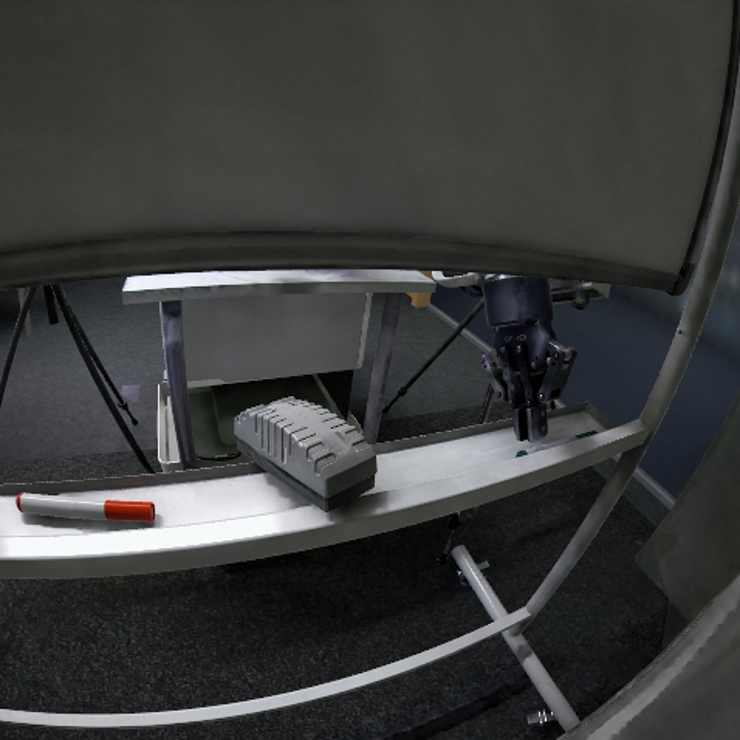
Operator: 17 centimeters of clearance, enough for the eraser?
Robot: yes
